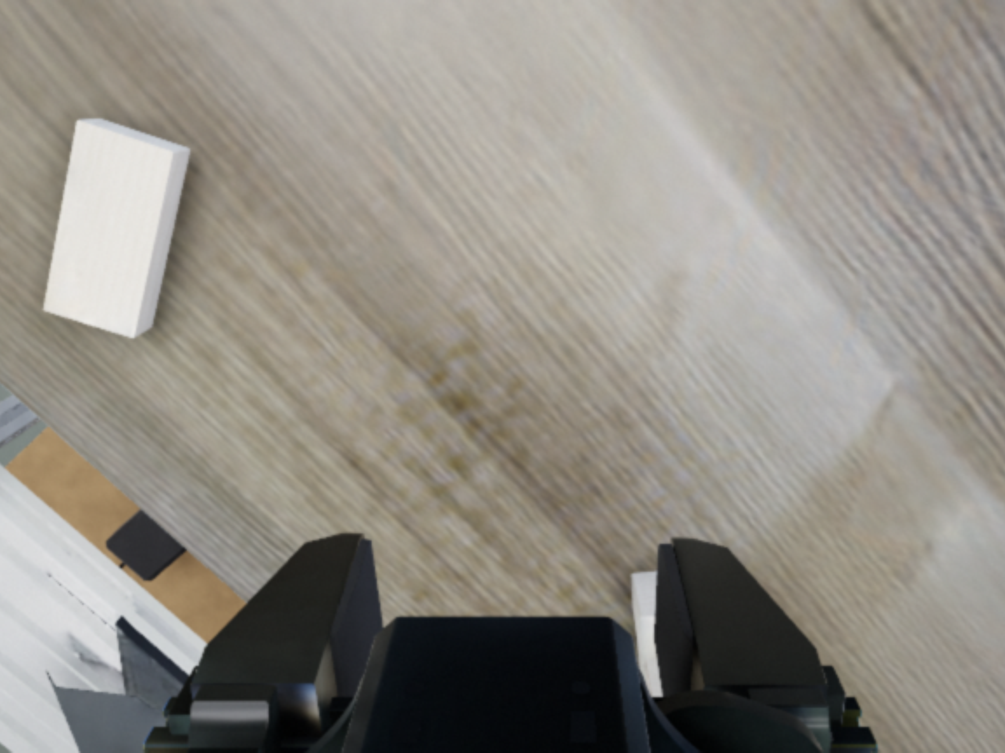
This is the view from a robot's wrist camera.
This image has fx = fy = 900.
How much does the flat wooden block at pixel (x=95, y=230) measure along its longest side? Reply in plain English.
The length of the flat wooden block at pixel (x=95, y=230) is about 6.3 cm.

